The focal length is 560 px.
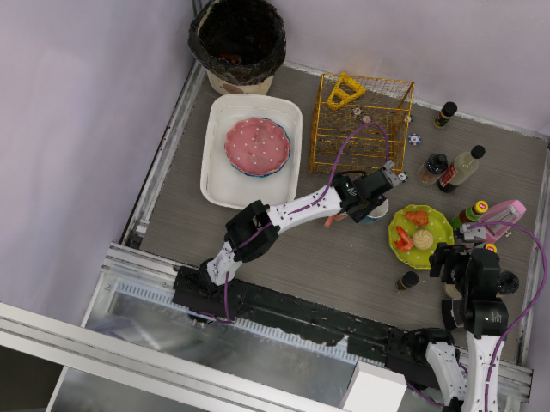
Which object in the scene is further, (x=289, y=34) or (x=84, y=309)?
(x=289, y=34)

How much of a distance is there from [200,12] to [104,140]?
0.492 meters

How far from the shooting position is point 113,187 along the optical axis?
1482 mm

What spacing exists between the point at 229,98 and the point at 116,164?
42.3cm

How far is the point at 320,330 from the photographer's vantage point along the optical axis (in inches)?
61.21

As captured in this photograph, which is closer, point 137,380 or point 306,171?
point 137,380

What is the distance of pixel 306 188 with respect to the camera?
168.5 cm

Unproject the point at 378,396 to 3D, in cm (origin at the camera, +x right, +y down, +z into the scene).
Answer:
(10.4, 19.2, 55.6)

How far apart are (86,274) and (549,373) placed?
1.253m

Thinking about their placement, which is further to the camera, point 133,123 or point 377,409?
point 133,123

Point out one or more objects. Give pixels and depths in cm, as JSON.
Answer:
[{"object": "trash bin", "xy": [226, 21], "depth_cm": 166.1}, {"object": "gold wire rack", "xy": [313, 132], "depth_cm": 169.4}, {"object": "pink plate", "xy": [250, 142], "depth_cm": 169.3}, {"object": "pink box", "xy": [520, 205], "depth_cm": 148.6}, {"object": "tall clear bottle", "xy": [449, 184], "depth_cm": 164.1}, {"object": "green plate", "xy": [438, 227], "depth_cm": 165.8}]

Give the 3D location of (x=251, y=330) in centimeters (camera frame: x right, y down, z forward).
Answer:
(-6.6, 34.8, 154.6)

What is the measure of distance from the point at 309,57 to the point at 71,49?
915 mm

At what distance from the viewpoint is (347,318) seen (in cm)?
157.3

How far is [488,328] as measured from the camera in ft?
3.626

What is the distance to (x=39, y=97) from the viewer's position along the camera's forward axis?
97.1 cm

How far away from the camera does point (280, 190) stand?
1674 millimetres

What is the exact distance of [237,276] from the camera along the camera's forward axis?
1.589 m
